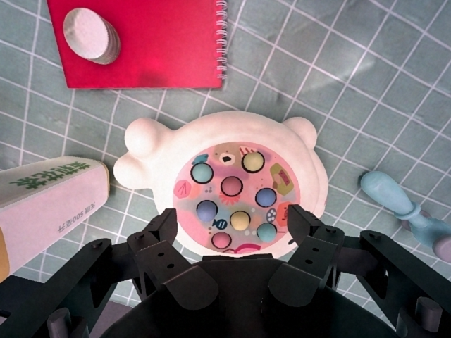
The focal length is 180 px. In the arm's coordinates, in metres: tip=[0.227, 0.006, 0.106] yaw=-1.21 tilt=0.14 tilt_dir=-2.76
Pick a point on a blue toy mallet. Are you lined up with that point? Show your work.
Blue toy mallet: at (423, 233)
Spot straight below the gripper: (229, 190)
Error right in the picture ~ 0.239 m
Error up in the picture ~ -0.072 m
Picture right, in the arm's axes = (cos(yaw), sin(yaw)) = (cos(-1.21), sin(-1.21)) = (0.353, -0.936)
Picture up, in the arm's axes = (-sin(yaw), cos(yaw)) = (0.936, 0.353)
Move = error right * picture right + error up * picture up = 0.239 * (0.353, -0.936) + (-0.072) * (0.936, 0.353) = (0.017, -0.249) m
Target = tip + move = (0.227, 0.006) + (0.017, -0.249) = (0.244, -0.243) m
Length of the move = sqrt(0.017**2 + (-0.249)**2) = 0.250 m
Lined up (within 0.02 m)? 0.250 >= 0.02, so no
